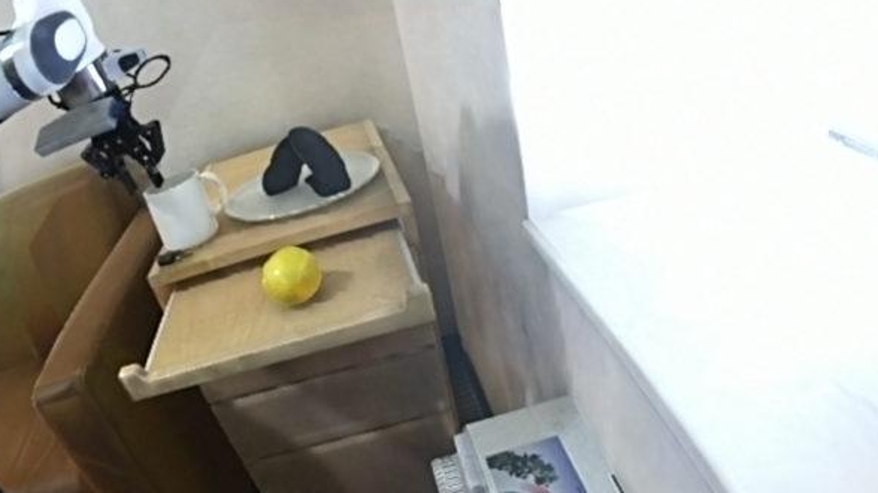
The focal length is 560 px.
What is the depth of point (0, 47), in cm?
45.2
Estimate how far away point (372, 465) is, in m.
1.003
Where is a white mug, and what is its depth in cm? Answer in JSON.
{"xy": [187, 205], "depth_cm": 75.5}
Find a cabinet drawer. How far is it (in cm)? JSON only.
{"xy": [378, 386], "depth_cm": 90.6}
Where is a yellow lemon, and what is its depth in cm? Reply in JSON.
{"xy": [287, 278], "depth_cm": 62.8}
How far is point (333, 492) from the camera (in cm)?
102.3
